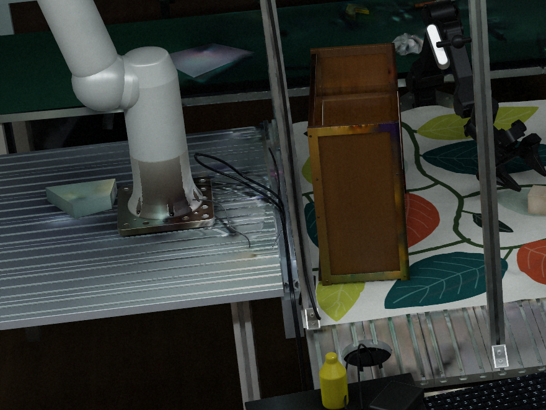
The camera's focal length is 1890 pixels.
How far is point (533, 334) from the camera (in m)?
3.914
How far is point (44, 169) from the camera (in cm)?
458.0
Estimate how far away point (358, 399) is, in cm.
372.2
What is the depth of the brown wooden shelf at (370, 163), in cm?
404.7
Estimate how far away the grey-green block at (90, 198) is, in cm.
445.9
